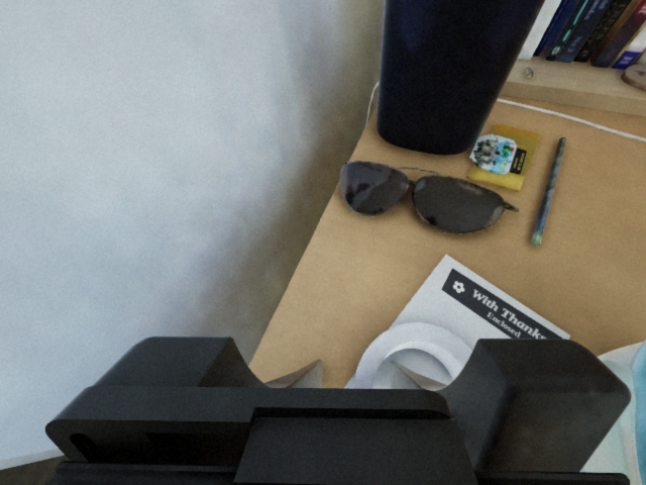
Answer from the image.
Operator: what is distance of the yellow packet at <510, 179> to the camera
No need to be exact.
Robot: around 9 inches
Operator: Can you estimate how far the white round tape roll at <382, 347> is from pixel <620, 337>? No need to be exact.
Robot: around 7 inches
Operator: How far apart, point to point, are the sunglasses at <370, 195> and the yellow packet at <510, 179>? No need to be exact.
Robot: around 6 inches
